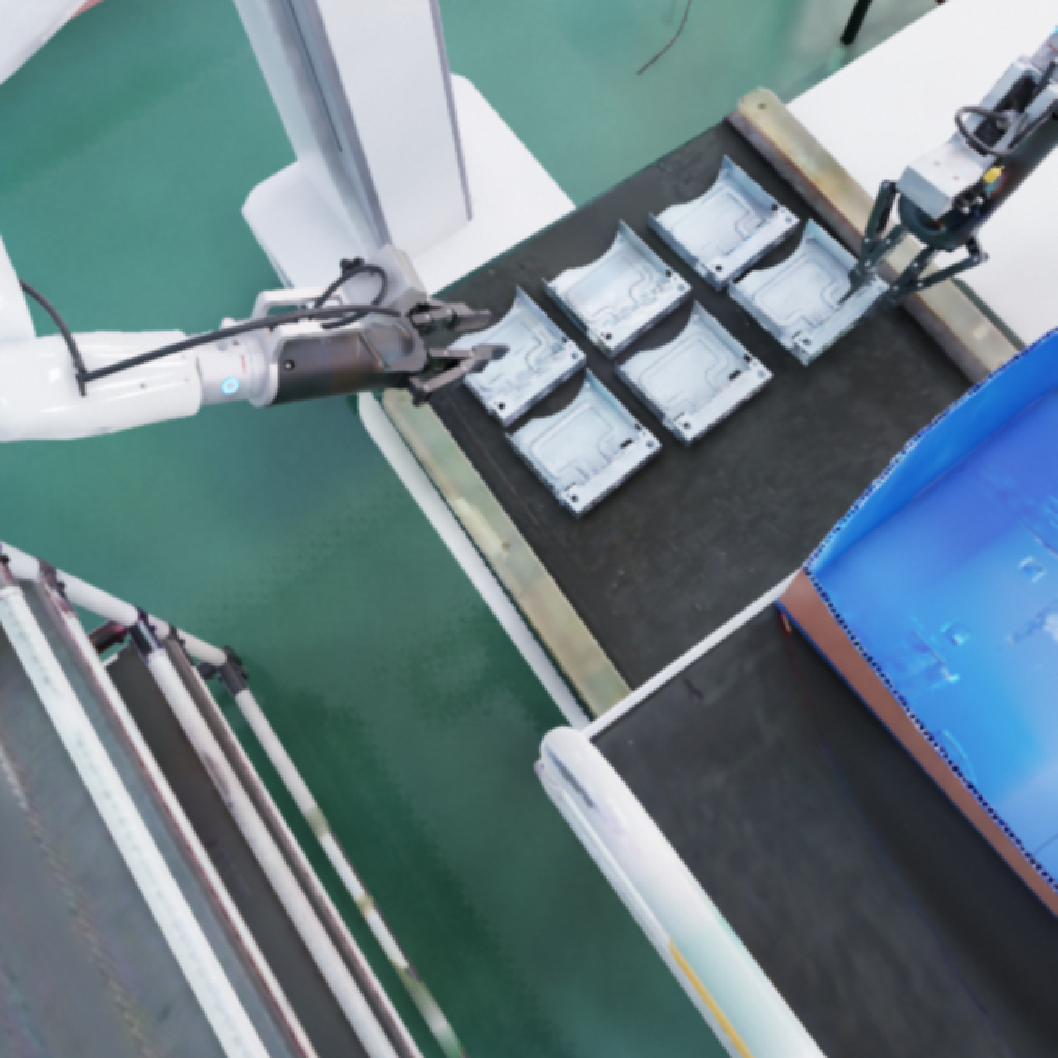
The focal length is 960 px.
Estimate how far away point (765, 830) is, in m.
0.666
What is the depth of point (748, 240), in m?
1.009
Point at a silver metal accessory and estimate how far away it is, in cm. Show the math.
Pixel: (783, 300)
Edges: (767, 330), (844, 248)
Apparent span = sqrt((844 - 767)^2 + (330 - 248)^2) = 112 px
Actual span: about 11.6 cm
Distance from the camera = focal length * actual span / apparent span = 960 * 11.6 / 112 = 99.4 cm
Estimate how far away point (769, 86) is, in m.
2.034
